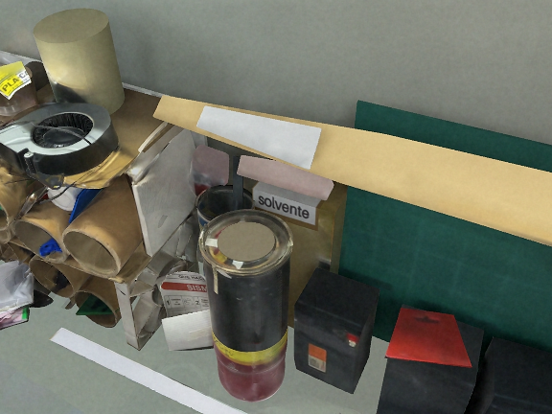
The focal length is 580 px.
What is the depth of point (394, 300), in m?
0.82
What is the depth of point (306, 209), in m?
0.74
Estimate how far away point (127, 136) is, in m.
0.74
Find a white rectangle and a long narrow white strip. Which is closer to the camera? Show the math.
White rectangle: pixel (289, 144), depth ≈ 63.9 cm
Long narrow white strip: pixel (99, 356), depth ≈ 89.9 cm
Compare the depths: 63.9 < 89.9
Closer: white rectangle
